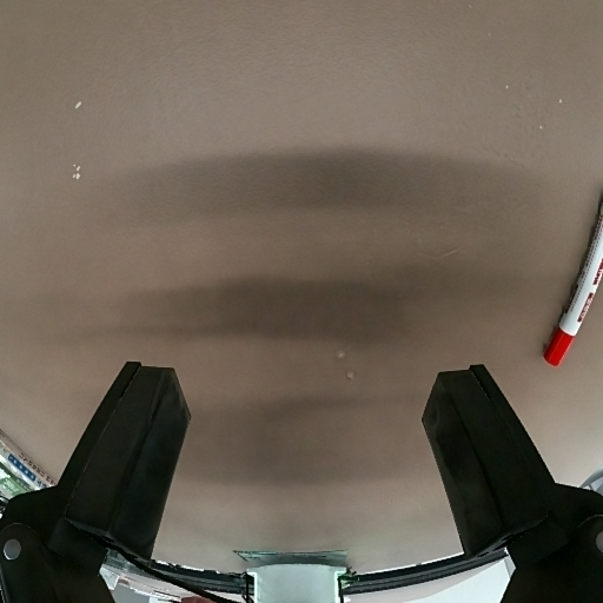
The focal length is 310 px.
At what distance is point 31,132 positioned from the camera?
112 mm

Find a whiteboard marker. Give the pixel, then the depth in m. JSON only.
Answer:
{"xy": [582, 291], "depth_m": 0.153}

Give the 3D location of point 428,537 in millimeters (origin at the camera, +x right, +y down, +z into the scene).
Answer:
(226, 422, 402)

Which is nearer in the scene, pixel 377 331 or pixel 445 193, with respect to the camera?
pixel 445 193

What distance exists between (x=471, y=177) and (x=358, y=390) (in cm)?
15.1

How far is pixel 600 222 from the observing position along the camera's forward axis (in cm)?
13.3

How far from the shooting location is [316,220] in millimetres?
147

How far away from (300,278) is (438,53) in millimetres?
139

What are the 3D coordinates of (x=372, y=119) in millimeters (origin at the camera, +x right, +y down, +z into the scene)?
(33, -84, 122)

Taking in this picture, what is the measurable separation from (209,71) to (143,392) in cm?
13.6

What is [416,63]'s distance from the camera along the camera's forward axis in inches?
4.22

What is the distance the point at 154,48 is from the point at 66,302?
16.5 cm

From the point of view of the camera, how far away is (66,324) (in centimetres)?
17.6

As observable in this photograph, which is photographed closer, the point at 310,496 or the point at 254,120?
the point at 254,120

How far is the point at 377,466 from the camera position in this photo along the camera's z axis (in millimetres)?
254

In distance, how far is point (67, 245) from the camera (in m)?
0.15

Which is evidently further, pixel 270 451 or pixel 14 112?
pixel 270 451

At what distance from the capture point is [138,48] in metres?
0.10
